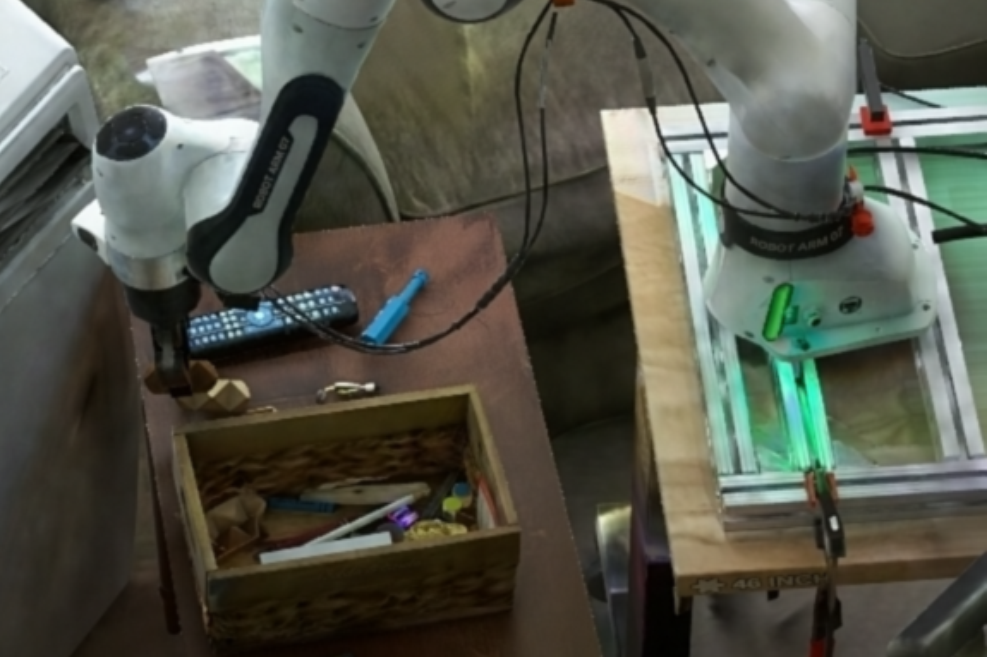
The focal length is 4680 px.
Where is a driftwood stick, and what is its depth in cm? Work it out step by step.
Pixel: (381, 494)
Opposite edges: (298, 498), (422, 491)
Apparent size = √((422 − 298)² + (498 − 491)²) = 124 px
Physical size ≈ 12.1 cm
Depth = focal length × physical size / apparent size = 4680 × 12.1 / 124 = 456.7 cm
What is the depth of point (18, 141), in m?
4.622
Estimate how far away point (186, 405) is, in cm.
466.4
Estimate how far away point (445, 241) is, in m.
4.827
